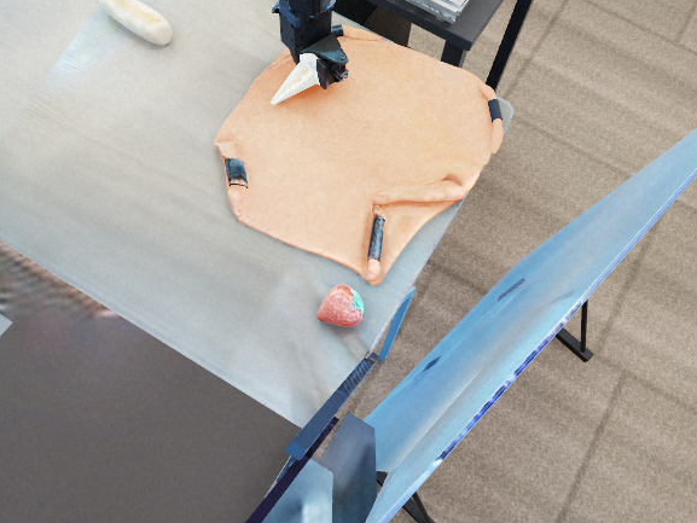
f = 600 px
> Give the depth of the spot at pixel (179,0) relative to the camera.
74.5 cm
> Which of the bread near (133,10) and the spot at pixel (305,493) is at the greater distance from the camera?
the bread near (133,10)
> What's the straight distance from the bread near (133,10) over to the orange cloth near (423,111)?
34.3 cm
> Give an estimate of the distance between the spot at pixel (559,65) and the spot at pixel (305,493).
154.6 cm
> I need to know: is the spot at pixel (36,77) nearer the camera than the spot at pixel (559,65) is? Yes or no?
yes
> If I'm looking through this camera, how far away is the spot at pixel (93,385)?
45.9 cm
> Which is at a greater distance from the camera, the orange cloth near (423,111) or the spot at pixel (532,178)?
the spot at pixel (532,178)
